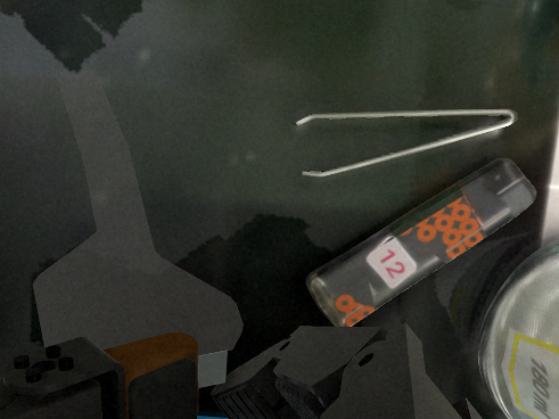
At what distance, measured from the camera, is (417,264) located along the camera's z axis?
18.1 cm

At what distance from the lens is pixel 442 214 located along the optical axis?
0.591 feet

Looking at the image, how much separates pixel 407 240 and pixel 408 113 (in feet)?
0.14

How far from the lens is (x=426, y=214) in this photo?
0.18 m

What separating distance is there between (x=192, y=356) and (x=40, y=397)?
0.04 meters

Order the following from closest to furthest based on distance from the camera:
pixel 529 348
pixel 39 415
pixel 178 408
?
pixel 39 415, pixel 178 408, pixel 529 348

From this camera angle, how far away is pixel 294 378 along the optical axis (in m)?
0.12

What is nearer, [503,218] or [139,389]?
[139,389]

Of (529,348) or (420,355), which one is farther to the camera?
(529,348)

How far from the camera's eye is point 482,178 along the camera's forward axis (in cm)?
18.0

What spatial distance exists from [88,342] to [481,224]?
0.13 meters

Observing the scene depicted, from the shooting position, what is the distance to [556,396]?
0.16 m

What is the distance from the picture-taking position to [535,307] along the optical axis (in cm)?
17.5

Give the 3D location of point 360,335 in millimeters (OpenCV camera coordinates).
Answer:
(18, 28, 120)

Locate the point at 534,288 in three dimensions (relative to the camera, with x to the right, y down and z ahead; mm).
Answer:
(83, 26, 178)

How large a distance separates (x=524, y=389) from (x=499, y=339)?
17mm

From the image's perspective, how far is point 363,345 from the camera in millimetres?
114
